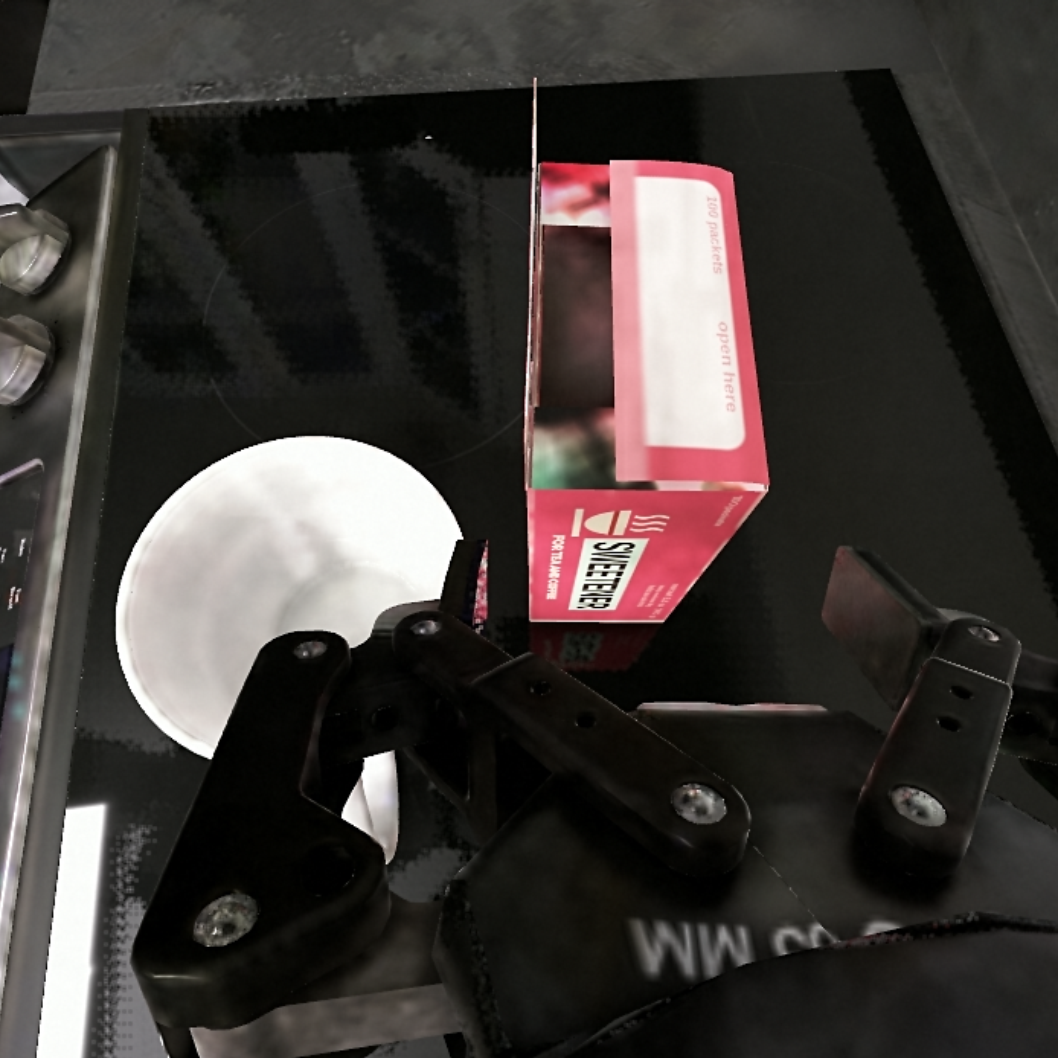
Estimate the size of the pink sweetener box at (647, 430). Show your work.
Actual span: about 18.0 cm
Opposite edges: (647, 160), (647, 621)
Apparent span = 621 - 160 = 461 px
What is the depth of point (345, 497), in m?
0.291
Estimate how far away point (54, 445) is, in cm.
34.6
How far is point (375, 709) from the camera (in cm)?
11.0
